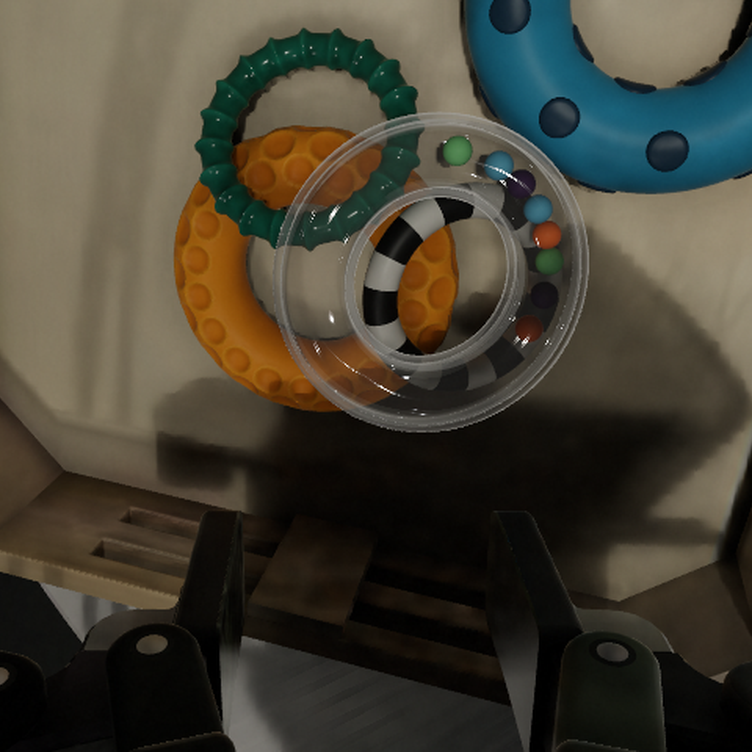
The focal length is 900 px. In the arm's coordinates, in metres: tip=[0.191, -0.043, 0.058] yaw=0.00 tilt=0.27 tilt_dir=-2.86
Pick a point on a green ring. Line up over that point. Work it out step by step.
Green ring: at (246, 72)
Where the gripper would land: (434, 381)
Offset right in the image ≈ -0.061 m
Offset up in the image ≈ 0.071 m
Image right, in the arm's axes = (cos(yaw), sin(yaw)) = (cos(0.00), sin(0.00)) = (1.000, 0.000)
Image up, in the arm's axes = (-sin(yaw), cos(yaw)) = (0.000, 1.000)
Move = offset right · image right + offset up · image up = -0.061 · (1.000, 0.000) + 0.071 · (0.000, 1.000) = (-0.061, 0.071) m
Goal = tip + move = (0.191, -0.043) + (-0.061, 0.071) = (0.130, 0.028) m
Distance to move = √((-0.061)² + 0.071²) = 0.094 m
Lined up to begin with (within 0.02 m)? 0.094 ≥ 0.02, so no
